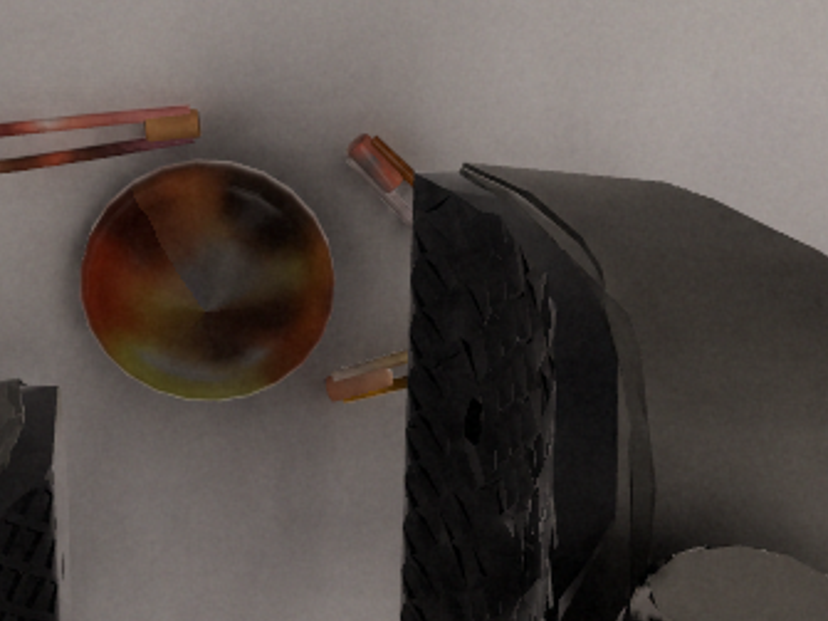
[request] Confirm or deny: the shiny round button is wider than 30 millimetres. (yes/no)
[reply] No
